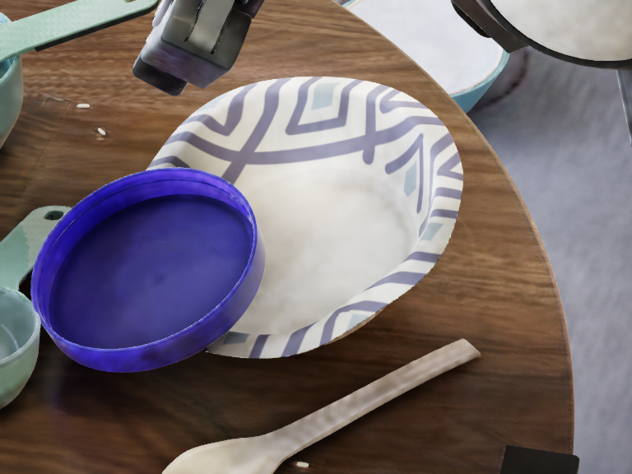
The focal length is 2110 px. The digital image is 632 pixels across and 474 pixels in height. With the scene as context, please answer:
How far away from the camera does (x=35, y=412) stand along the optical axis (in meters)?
0.83

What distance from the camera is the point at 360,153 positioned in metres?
0.90

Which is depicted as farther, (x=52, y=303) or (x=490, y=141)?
(x=490, y=141)

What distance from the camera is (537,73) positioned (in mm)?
2084

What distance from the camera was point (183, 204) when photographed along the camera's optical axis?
34.13 inches

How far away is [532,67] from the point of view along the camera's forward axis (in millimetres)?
2092

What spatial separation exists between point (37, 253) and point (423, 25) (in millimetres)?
1231

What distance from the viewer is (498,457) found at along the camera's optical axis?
811 millimetres

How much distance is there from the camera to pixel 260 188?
35.88 inches

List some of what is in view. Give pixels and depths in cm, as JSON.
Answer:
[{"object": "wooden spoon", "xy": [285, 440], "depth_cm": 81.3}, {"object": "blue lid", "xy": [182, 224], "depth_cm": 86.0}]

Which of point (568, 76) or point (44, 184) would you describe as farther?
point (568, 76)

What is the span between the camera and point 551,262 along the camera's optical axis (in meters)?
1.88

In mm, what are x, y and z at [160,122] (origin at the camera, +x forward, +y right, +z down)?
(977, -72, -53)

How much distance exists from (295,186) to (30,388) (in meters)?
0.15

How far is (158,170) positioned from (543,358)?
17.4 centimetres

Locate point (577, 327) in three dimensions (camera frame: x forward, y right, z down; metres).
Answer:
(1.825, 0.226, 0.079)

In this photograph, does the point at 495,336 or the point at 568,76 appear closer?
the point at 495,336

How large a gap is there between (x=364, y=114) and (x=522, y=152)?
1116mm
